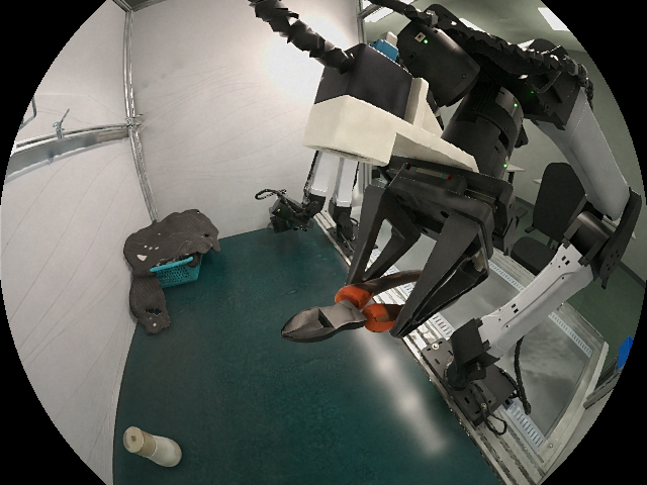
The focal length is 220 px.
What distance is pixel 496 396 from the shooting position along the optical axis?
27.3cm

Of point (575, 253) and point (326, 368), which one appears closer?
point (575, 253)

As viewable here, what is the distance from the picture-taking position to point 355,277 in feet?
0.502

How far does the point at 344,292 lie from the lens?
0.137m

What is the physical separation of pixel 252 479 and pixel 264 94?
1.131 m

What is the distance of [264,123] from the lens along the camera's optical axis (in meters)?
0.807

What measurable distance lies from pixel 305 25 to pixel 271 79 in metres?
0.921

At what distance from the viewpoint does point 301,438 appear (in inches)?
11.21

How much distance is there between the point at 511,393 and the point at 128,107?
145.4 centimetres

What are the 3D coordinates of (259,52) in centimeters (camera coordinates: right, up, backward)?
(-25.5, 75.8, -63.9)

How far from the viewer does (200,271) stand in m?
0.721

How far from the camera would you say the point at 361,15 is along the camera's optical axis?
619 mm

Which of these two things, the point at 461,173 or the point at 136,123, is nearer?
the point at 461,173

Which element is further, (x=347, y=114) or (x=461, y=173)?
(x=461, y=173)

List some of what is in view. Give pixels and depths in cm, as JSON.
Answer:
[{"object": "cream coloured container", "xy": [172, 445], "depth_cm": 21.4}, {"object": "turquoise basket", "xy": [193, 274], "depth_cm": 65.0}, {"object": "dark grey shirt", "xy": [191, 233], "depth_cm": 70.7}]

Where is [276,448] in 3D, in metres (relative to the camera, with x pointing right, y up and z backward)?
(-0.081, -0.356, -0.266)

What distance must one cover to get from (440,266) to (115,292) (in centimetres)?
78.0

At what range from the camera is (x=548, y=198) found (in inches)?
40.91
